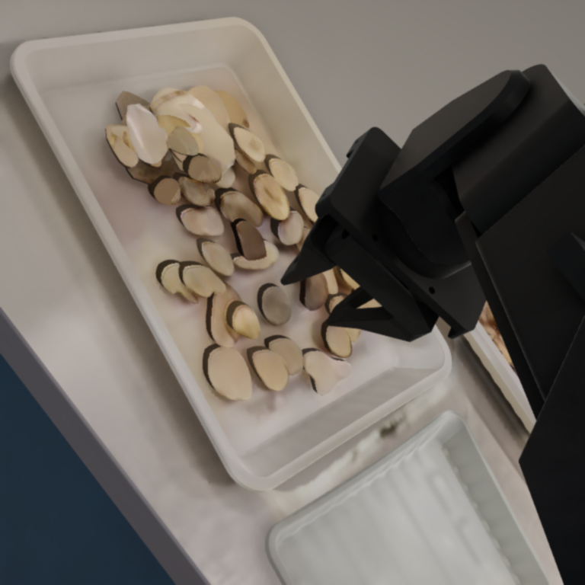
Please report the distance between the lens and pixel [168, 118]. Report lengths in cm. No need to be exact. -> around 59 centimeters
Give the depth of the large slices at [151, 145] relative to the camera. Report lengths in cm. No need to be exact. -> around 58 centimeters
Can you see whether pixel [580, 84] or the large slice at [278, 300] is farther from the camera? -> pixel [580, 84]
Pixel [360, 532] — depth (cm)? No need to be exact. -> around 56 centimeters
